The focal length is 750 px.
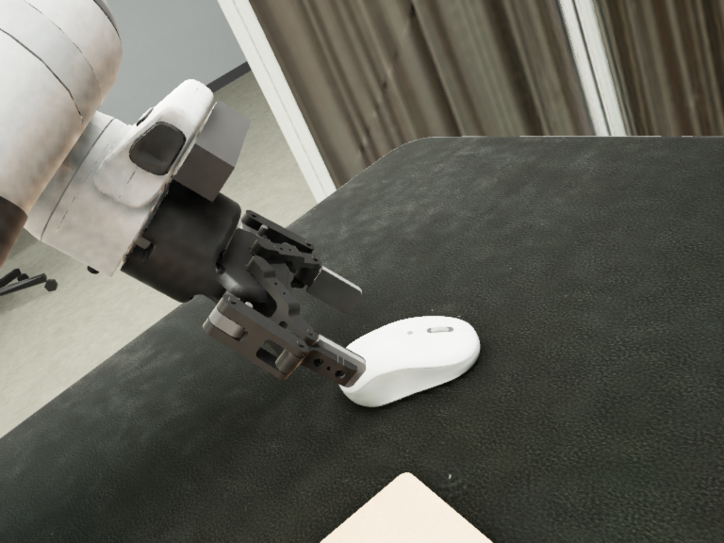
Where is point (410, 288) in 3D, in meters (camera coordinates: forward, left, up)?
(0.640, -0.042, -0.015)

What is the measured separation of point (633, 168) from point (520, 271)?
0.160 m

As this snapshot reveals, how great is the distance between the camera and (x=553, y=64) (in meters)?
1.169

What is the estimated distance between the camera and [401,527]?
0.409 meters

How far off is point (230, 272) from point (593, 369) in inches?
9.17

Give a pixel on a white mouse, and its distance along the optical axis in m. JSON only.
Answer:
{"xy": [414, 368], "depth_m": 0.504}

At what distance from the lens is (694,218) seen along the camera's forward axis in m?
0.557

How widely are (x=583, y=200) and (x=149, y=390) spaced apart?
1.380ft

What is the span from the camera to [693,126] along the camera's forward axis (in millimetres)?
1134

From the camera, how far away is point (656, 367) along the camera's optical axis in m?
0.444

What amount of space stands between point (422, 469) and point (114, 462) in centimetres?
28.0

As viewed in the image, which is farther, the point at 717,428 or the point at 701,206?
the point at 701,206

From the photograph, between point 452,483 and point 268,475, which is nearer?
point 452,483

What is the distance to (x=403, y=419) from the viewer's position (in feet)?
1.639

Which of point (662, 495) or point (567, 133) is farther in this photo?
point (567, 133)

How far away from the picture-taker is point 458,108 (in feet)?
3.906

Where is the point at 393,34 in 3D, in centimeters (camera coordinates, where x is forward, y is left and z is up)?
(113.2, -4.8, 35.9)

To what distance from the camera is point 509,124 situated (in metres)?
1.208
